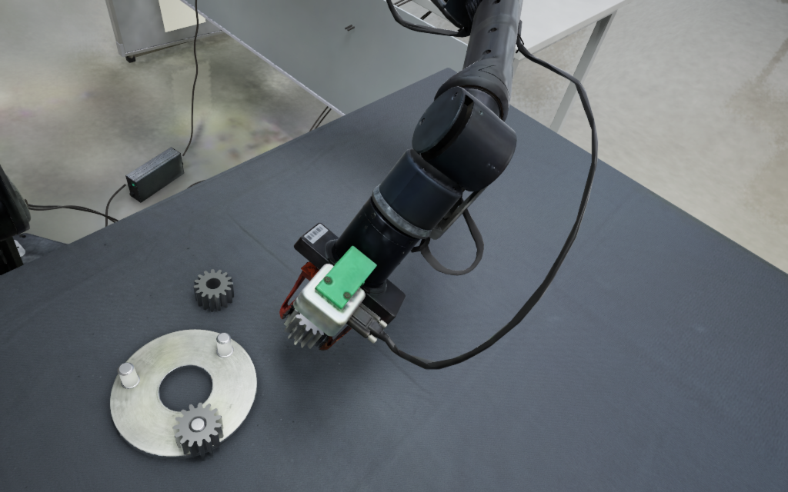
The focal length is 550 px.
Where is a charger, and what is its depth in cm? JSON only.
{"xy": [138, 185], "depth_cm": 184.9}
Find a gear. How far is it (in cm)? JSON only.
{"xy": [219, 289], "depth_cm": 60.7}
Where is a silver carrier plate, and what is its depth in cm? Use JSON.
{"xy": [228, 390], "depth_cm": 54.9}
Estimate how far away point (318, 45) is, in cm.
166.7
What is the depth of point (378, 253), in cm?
45.8
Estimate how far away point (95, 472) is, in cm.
48.7
